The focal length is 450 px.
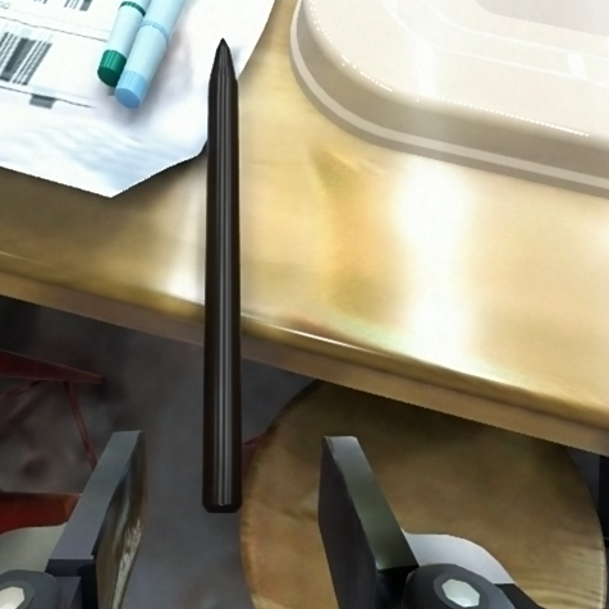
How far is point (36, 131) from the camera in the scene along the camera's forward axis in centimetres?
10.8

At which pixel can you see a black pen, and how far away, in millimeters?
(224, 100), 141 millimeters

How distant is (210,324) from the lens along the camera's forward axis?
0.382 feet

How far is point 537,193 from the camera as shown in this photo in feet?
0.521

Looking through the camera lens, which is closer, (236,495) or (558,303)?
(236,495)

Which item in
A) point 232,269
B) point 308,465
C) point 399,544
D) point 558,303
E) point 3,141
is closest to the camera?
point 399,544

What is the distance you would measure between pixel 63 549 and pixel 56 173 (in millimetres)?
72

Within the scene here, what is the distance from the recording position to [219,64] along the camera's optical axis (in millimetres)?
147

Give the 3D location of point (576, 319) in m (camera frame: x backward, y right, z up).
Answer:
(-0.145, 0.077, -0.005)

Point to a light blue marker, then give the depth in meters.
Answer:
[134,72], 0.134 meters

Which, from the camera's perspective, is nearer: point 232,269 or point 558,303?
point 232,269

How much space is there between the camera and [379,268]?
5.55 inches

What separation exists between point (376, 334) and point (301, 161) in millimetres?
62

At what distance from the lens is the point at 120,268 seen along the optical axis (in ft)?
0.418

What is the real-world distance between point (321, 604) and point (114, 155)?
40.9 cm

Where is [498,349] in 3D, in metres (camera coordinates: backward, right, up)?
(-0.138, 0.054, -0.013)

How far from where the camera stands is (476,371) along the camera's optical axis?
0.134 m

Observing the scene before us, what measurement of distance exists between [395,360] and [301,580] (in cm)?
34.2

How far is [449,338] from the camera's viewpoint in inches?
5.38
